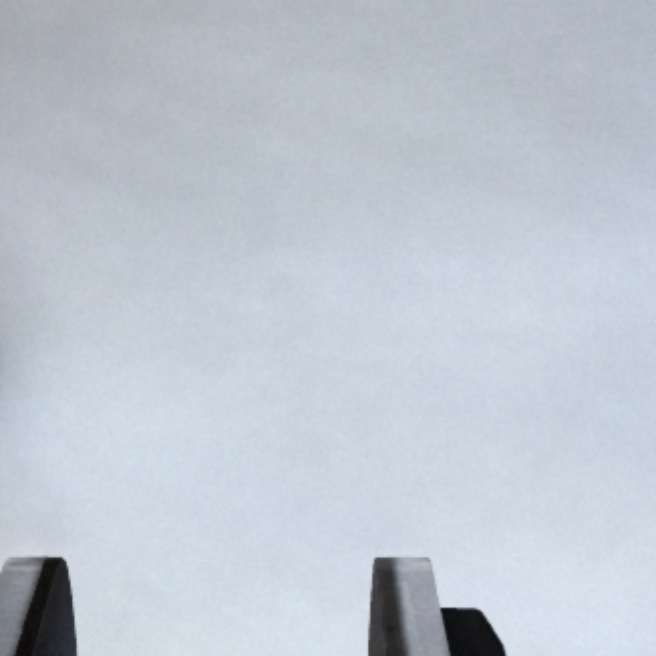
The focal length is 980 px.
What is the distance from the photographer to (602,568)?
0.871ft

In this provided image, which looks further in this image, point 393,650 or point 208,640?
point 208,640

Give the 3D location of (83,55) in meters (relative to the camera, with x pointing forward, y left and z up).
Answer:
(0.179, 0.045, 0.050)

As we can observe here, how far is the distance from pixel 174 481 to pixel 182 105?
10.1cm

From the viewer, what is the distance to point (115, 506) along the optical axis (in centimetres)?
25.0

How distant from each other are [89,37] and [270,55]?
33 millimetres

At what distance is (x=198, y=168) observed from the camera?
193 mm

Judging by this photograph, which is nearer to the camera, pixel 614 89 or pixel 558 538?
pixel 614 89

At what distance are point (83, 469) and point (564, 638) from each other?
0.145 meters

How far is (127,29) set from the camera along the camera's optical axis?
0.176 meters

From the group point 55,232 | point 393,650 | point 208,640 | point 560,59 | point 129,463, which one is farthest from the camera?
point 208,640

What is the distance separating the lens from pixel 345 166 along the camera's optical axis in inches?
7.61

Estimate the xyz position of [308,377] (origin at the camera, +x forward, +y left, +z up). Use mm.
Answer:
(225, 4, -11)

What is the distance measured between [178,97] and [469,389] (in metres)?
0.094

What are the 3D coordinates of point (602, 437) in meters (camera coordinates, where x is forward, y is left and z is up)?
(0.237, -0.065, -0.026)

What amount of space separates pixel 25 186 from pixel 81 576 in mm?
120

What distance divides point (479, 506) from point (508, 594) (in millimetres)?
37

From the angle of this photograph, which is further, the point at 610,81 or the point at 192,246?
the point at 192,246

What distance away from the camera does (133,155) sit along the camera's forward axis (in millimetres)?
191

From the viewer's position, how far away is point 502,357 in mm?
222

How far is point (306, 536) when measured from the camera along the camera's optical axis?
0.257m

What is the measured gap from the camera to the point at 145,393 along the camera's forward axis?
0.747 ft

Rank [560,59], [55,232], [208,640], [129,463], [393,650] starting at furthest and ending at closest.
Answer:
1. [208,640]
2. [129,463]
3. [55,232]
4. [560,59]
5. [393,650]
